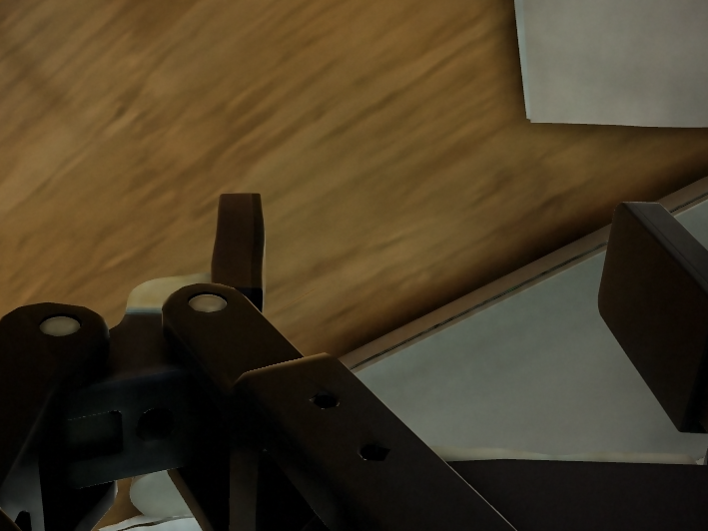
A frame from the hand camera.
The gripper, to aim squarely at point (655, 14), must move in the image up.
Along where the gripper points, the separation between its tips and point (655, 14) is 3 inches.
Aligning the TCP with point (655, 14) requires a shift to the right.
